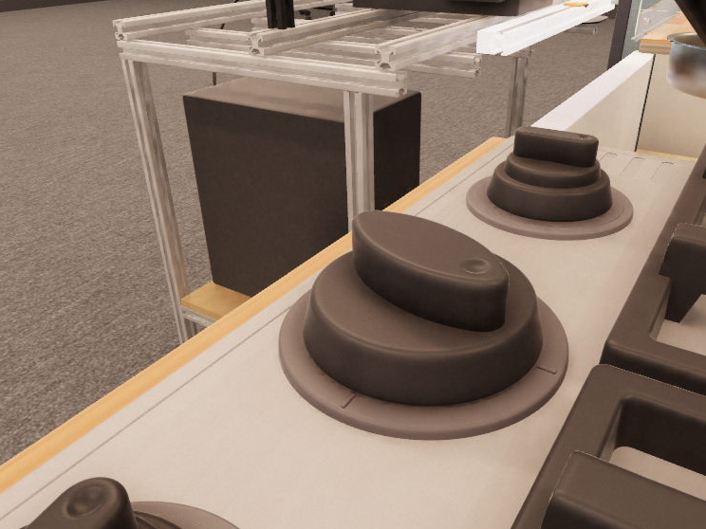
**Guess how far the point at column 87, row 392 is from the lens. Report lengths in m. Leave out the unit.**
0.929

**So how far away from us is the point at column 203, row 501 in this picture, in m? Leave out the unit.**
0.090

**What's the depth to the point at column 679, row 201, in m? Leave out the unit.**
0.155

**What's the camera depth reading for the knob at column 426, row 308, in m? Leave out the unit.**
0.107

**From where this photo was taken, how far away is the point at column 329, row 162, in m? Leave out the unit.**
0.644

**What's the distance to the point at column 9, row 318 from the camera position, in m? Leave out the unit.**
1.117

**Please report the distance between the lens and the point at column 184, row 134. Report lengths in m. Leave out the unit.**
2.086

**How far away does the point at column 48, row 193 sit from the point where this was shot, in m? Leave out the unit.**
1.640

